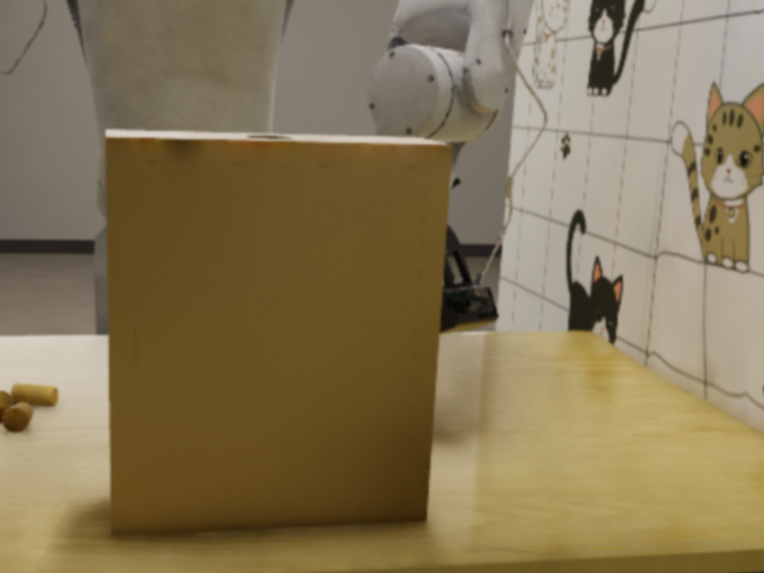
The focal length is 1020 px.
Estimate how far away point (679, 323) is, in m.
1.089
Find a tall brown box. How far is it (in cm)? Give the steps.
Position in the image: (223, 286)
Opposite edges: (279, 134), (279, 528)
Apparent size = 528 - 134 = 394 px
Actual size ≈ 27.1 cm
Distance = focal length · actual size / apparent size = 1020 · 27.1 / 394 = 70.2 cm
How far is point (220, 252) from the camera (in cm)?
66.1
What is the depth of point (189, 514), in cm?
70.2
